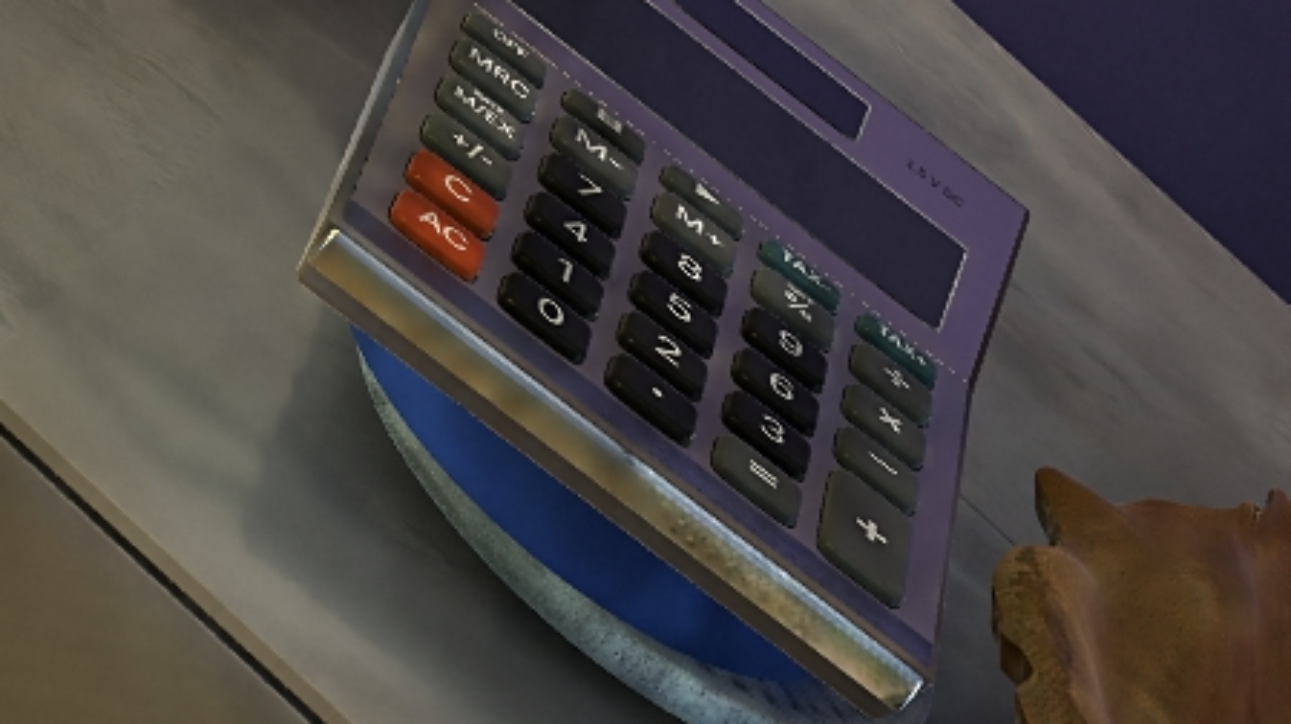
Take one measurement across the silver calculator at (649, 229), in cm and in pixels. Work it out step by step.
Real size ~ 10.2 cm
Endpoints: (394, 35), (963, 469)
Size in pixels = sqrt((963 - 394)**2 + (469 - 35)**2) = 716 px
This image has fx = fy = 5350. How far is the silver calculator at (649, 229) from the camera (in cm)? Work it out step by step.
Depth = focal length * real size / size in pixels = 5350 * 10.2 / 716 = 76.2 cm
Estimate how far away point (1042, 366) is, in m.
0.967
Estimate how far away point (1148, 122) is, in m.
1.112
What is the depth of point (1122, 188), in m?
1.082
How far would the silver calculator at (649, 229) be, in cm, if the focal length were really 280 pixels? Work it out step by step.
Depth = focal length * real size / size in pixels = 280 * 10.2 / 716 = 4.0 cm
